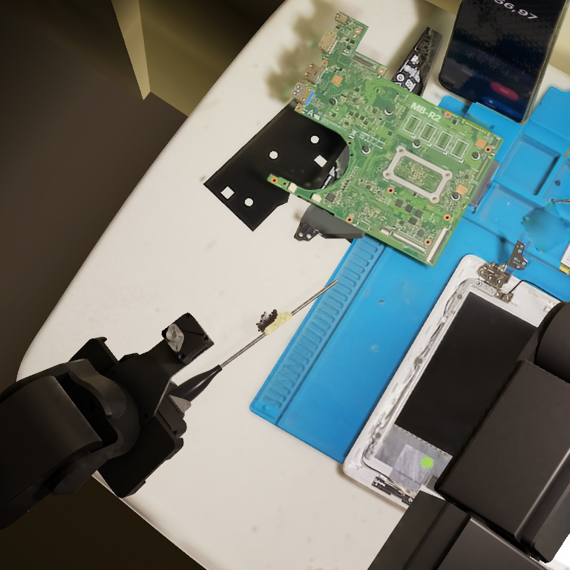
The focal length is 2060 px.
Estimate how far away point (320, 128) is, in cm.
164.2
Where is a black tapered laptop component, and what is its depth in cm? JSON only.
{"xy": [415, 64], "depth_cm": 164.0}
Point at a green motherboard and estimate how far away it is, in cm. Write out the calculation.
Pixel: (398, 175)
Opposite edges: (293, 90), (485, 193)
Apparent span = sqrt((485 - 293)^2 + (193 - 90)^2) = 218 px
Real span ≈ 17.1 cm
Distance = focal length * real span / apparent span = 2060 * 17.1 / 218 = 161.6 cm
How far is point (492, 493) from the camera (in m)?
1.271
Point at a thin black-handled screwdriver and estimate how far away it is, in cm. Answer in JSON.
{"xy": [188, 392], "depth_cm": 156.1}
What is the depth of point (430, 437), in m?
1.565
